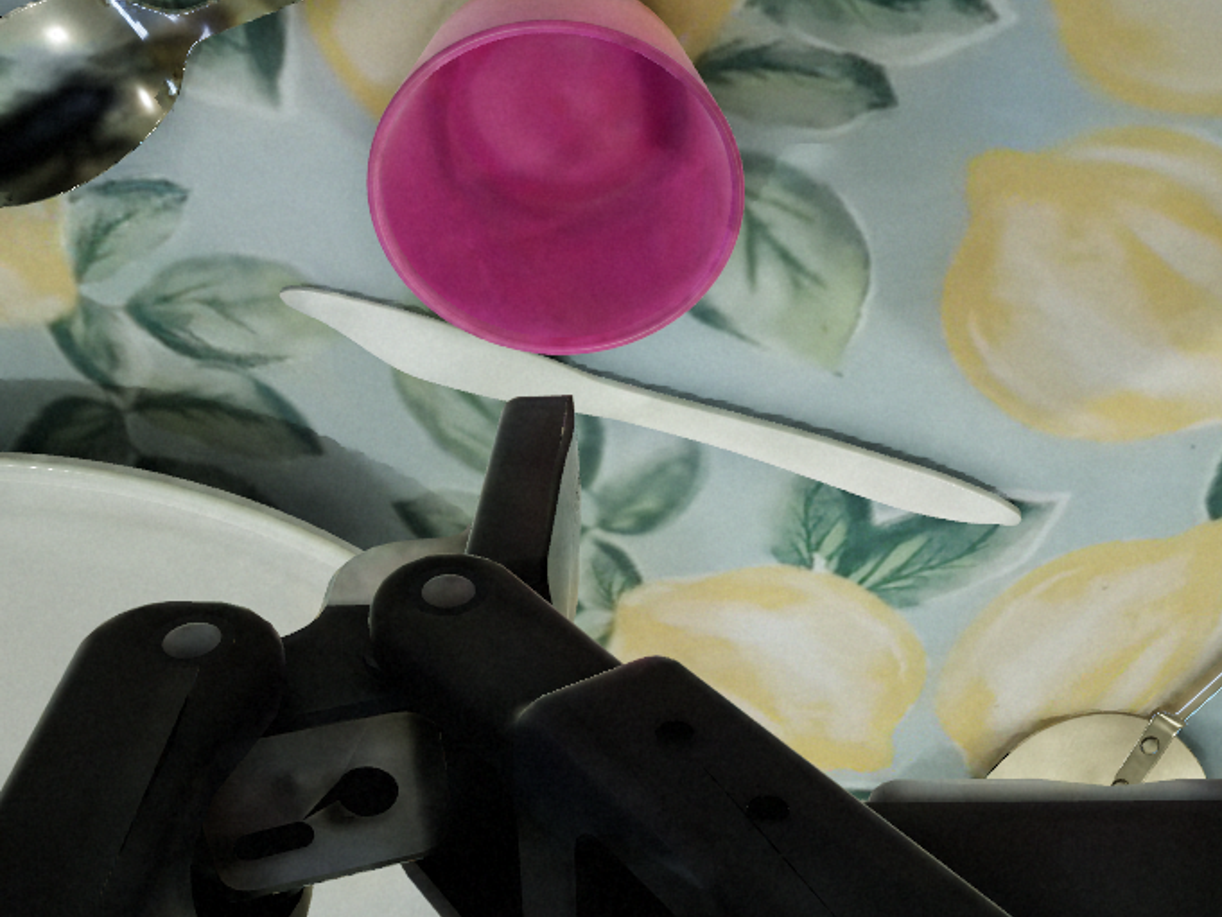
What is the true 3D distance from the pink cup at (623,196) to the steel teaspoon at (83,92)? [m] Approx. 0.093 metres.
From the camera, how far is the thin white utensil? [m] Approx. 0.298 metres.
